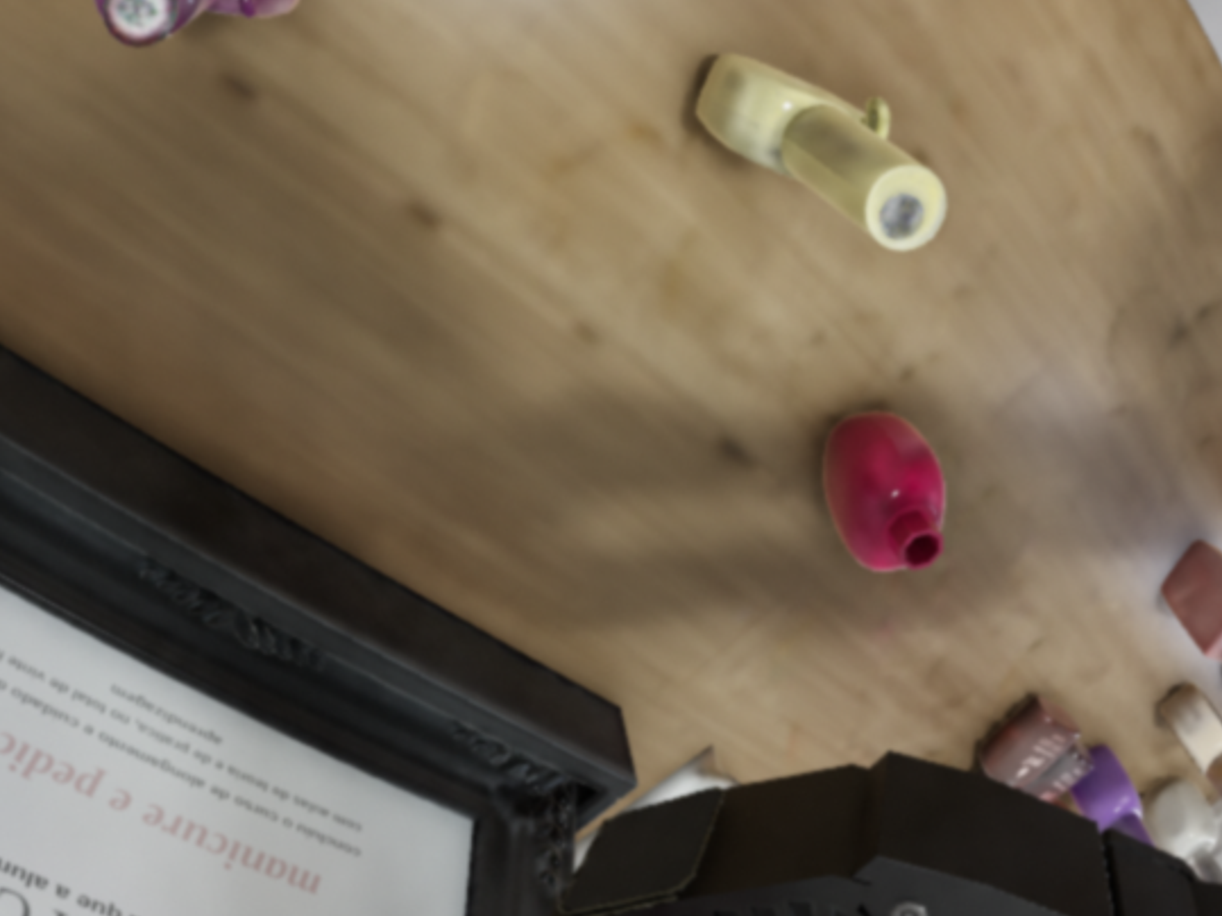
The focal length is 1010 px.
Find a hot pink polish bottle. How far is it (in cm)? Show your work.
Location: (876, 524)
Endpoints: (884, 413), (884, 571)
Span in pixels = 571 - 413 = 158 px
Physical span ≈ 4.4 cm
Distance = focal length · physical span / span in pixels = 1010 · 4.4 / 158 = 28.1 cm
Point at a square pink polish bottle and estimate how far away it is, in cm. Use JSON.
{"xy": [1220, 608], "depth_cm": 30.2}
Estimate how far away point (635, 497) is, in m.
0.291
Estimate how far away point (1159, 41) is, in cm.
21.7
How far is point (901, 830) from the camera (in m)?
0.115
